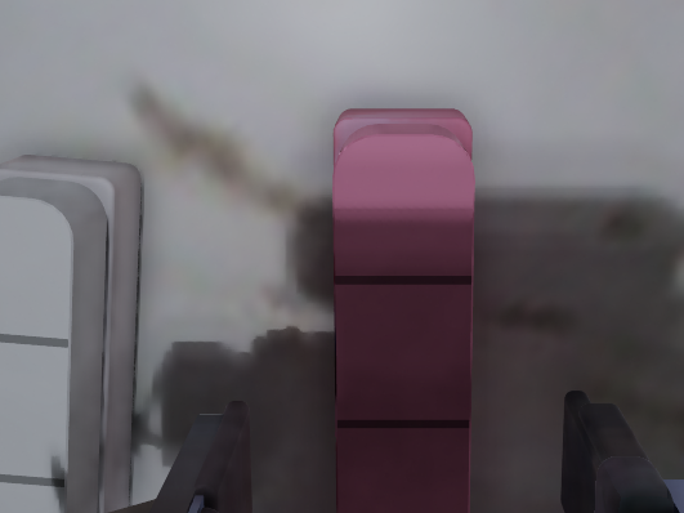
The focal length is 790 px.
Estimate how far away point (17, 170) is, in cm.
18.1
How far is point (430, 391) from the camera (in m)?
0.17
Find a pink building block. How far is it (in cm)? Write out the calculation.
Position in the image: (423, 237)
Edges: (335, 377), (471, 377)
Size in pixels = 471 − 335 = 136 px
Physical size ≈ 2.9 cm
Distance = focal length × physical size / size in pixels = 790 × 2.9 / 136 = 16.8 cm
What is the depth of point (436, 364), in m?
0.17
